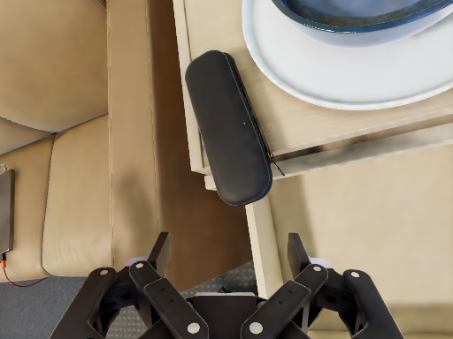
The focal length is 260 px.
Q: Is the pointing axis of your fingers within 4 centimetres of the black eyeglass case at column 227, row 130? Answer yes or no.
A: No.
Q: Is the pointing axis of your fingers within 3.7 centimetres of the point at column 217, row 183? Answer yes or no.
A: Yes.
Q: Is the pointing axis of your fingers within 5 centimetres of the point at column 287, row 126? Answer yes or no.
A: No.
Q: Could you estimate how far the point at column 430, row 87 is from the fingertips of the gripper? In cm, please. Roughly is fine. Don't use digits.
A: Twenty-one centimetres.
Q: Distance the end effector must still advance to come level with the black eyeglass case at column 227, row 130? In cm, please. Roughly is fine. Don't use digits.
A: Eight centimetres.
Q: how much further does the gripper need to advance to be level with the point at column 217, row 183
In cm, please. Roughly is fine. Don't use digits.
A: Seven centimetres.
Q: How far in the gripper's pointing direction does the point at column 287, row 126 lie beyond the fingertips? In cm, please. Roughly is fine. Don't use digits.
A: Ten centimetres.
